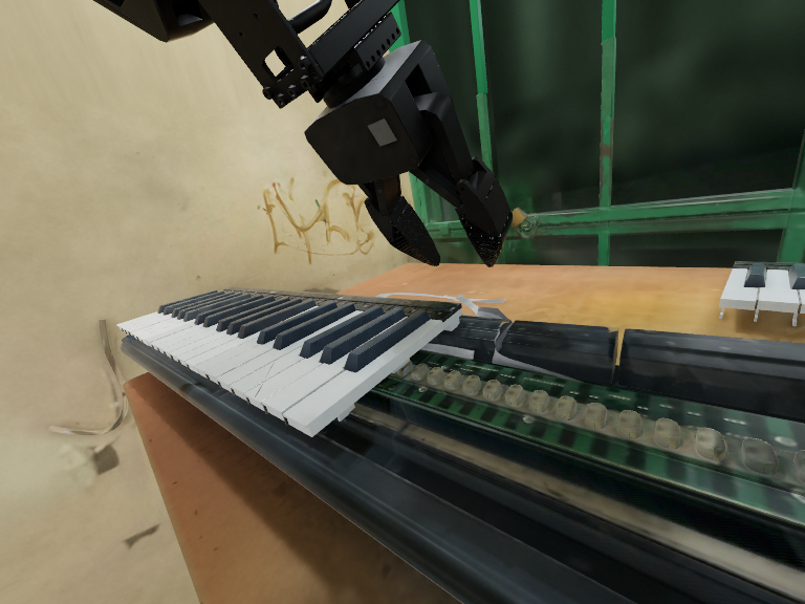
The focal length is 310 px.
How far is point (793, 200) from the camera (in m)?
0.418
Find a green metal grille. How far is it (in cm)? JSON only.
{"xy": [791, 199], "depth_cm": 42.0}
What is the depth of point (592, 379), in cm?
21.4
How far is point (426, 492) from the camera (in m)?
0.153
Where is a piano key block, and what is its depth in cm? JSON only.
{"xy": [300, 379], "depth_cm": 21.1}
